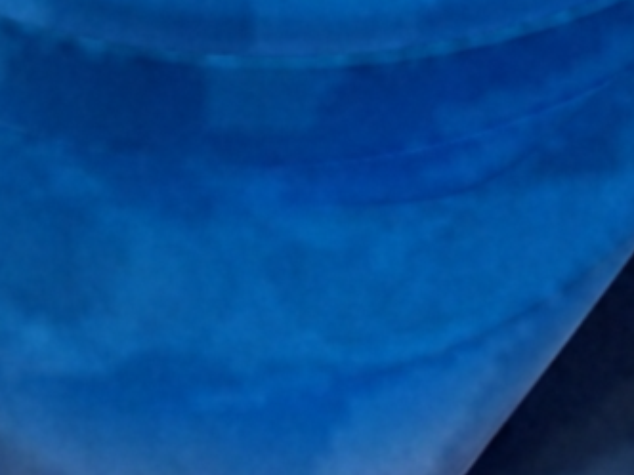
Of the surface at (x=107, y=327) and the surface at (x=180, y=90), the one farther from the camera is the surface at (x=107, y=327).
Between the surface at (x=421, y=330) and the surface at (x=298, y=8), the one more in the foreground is the surface at (x=298, y=8).
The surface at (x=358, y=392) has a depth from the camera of 13.8 cm.
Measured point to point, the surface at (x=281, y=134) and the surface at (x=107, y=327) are 3.3 cm apart.
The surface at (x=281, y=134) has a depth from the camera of 9.7 cm.
